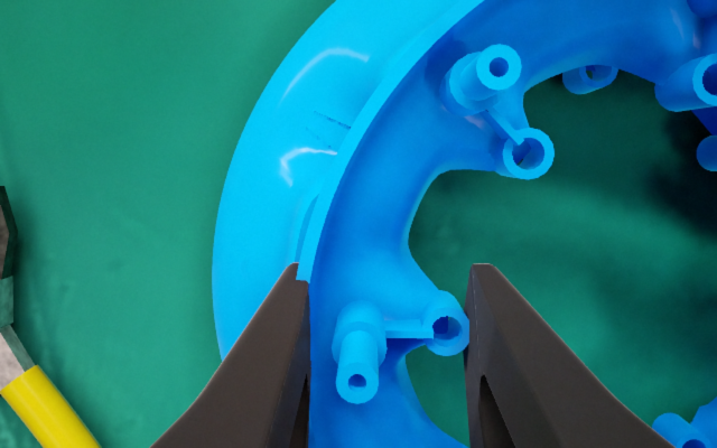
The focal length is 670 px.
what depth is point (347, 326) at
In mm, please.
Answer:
about 84mm
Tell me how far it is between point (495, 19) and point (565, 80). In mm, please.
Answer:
about 63mm
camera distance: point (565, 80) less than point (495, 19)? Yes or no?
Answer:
no
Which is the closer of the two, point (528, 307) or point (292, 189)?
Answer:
point (528, 307)
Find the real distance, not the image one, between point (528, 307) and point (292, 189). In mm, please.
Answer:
about 54mm
